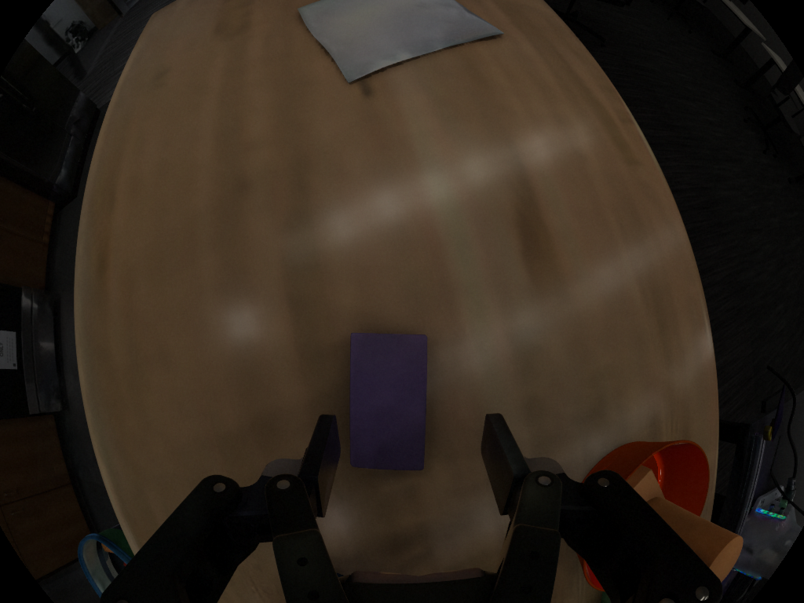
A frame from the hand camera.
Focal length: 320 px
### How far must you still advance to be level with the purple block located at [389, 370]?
3.1 cm

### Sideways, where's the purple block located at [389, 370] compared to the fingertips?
left by 1.0 cm

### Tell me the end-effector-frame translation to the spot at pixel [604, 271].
right by 14.4 cm / up by 5.7 cm / forward by 8.7 cm

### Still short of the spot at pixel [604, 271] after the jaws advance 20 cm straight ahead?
no

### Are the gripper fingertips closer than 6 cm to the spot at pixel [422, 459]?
yes

